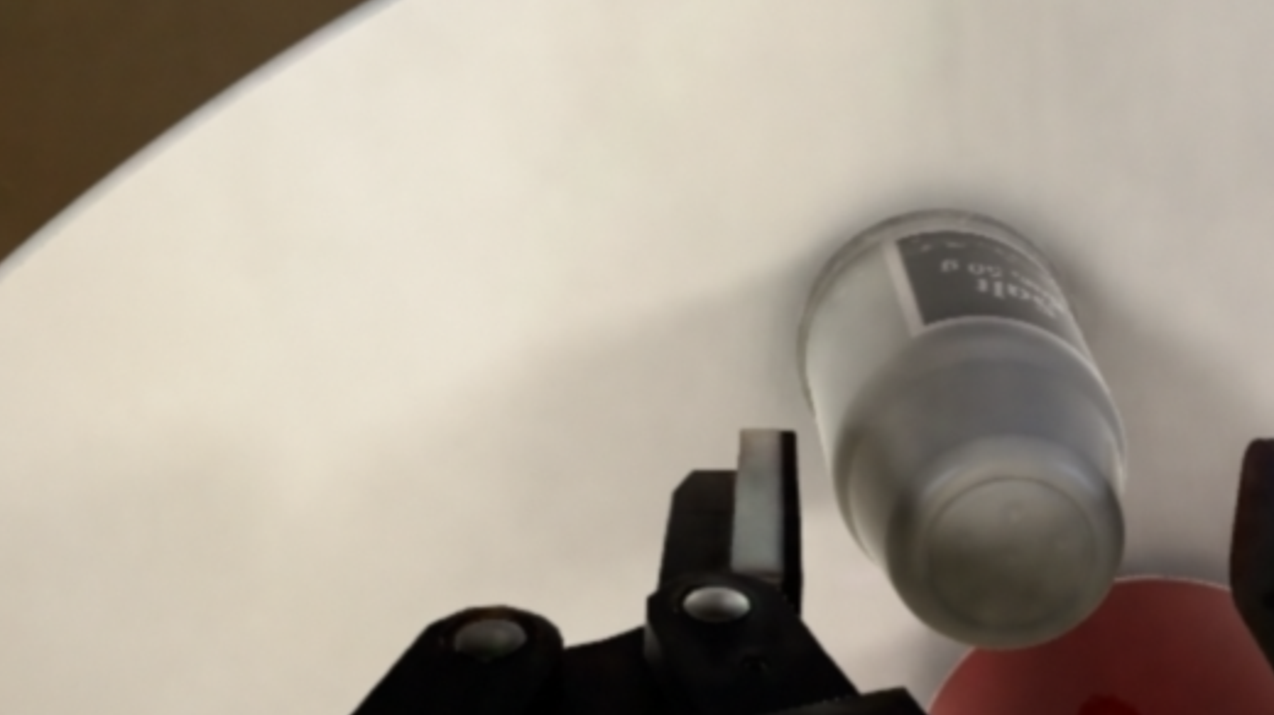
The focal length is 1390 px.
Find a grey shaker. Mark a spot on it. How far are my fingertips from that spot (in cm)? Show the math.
Where the fingertips would meet: pixel (1007, 497), depth ≈ 16.6 cm
Grey shaker: pixel (981, 449), depth ≈ 15.7 cm
Forward = object depth - fingertip depth = 15.7 - 16.6 = -0.9 cm
Right of the fingertips ≈ -0.5 cm
Down from the fingertips ≈ -0.7 cm
Straight-line distance = √(forward² + right² + down²) = √((-0.9)² + (-0.5)² + (-0.7)²) = 1.2 cm
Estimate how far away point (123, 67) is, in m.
0.950
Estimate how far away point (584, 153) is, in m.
0.220
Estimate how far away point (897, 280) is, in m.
0.199
